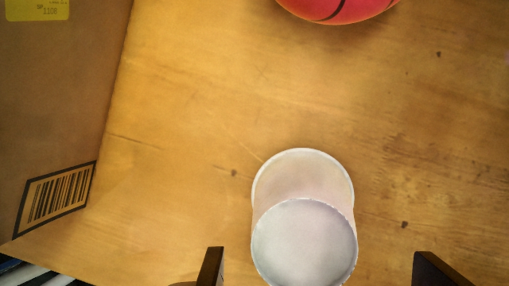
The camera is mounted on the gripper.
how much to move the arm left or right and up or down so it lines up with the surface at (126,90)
That's 5.6 inches left and 3.2 inches up.

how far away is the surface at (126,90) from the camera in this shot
The surface at (126,90) sits about 12.1 inches away.

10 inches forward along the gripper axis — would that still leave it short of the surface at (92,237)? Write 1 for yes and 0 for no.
0

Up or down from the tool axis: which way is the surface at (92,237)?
Go down.

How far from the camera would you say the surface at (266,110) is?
About 11.6 inches.

